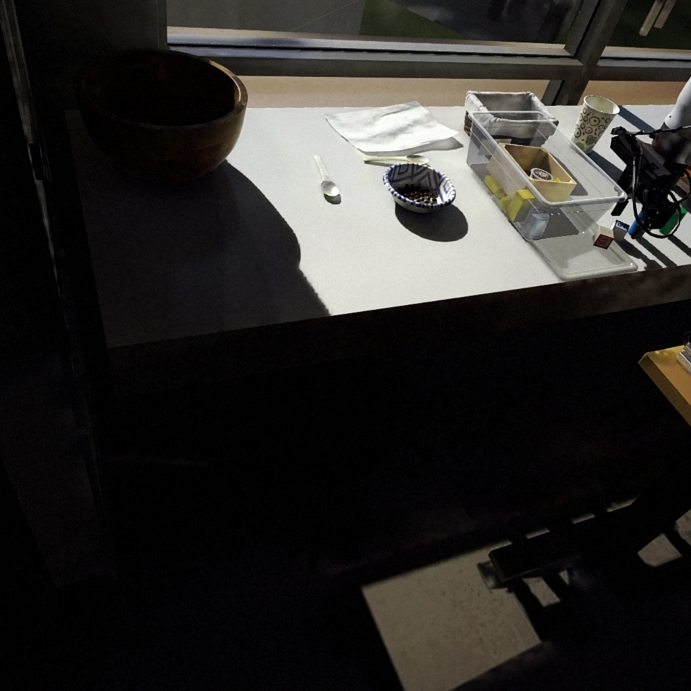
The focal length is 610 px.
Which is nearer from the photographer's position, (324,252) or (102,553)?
(324,252)

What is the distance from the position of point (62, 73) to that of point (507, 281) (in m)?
0.94

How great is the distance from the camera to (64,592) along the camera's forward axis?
1308 millimetres

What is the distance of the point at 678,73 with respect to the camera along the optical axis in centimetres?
194.9

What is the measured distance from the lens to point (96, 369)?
5.516 feet

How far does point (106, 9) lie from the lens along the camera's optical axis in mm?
1131

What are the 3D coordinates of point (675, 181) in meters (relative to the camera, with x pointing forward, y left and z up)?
(1.158, -0.624, 0.311)

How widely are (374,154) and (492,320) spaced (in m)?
0.47

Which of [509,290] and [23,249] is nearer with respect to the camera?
[23,249]

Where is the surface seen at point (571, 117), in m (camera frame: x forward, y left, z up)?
(1.667, -0.614, 0.622)

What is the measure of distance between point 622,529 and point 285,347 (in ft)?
3.25

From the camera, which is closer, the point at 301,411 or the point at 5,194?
the point at 5,194

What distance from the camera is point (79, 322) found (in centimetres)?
153.6

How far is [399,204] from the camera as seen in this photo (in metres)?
1.23

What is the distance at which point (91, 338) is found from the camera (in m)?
1.59

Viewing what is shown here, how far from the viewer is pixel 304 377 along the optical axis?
131.6 cm

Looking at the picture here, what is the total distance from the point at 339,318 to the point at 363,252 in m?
0.17
